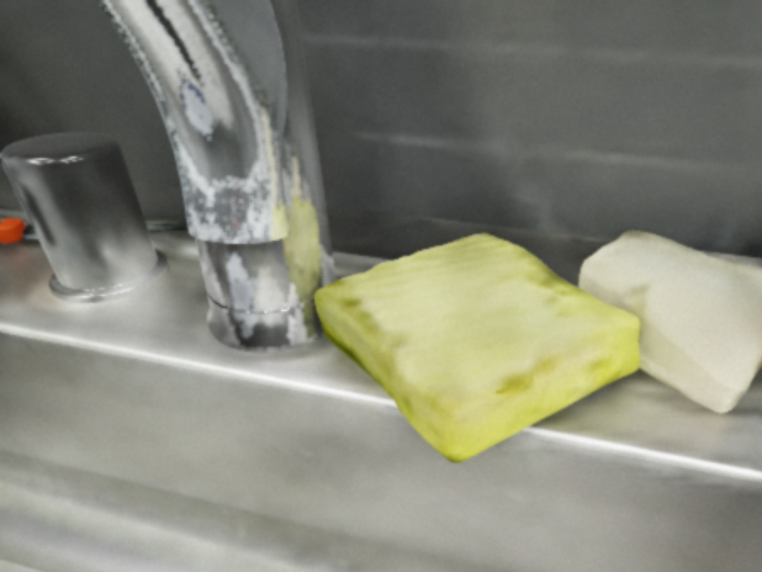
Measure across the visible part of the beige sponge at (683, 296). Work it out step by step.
Actual span ≈ 5.2 cm
Endpoints: (646, 372), (705, 254)
Apparent span = sqrt((705 - 646)^2 + (372 - 254)^2) = 132 px
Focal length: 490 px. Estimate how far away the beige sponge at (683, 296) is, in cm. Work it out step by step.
Distance = focal length * actual span / apparent span = 490 * 5.2 / 132 = 19.3 cm
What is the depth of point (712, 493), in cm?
15.5
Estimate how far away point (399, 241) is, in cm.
27.2
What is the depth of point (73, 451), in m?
0.243
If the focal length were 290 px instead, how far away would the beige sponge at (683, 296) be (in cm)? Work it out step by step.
Distance = focal length * actual span / apparent span = 290 * 5.2 / 132 = 11.4 cm
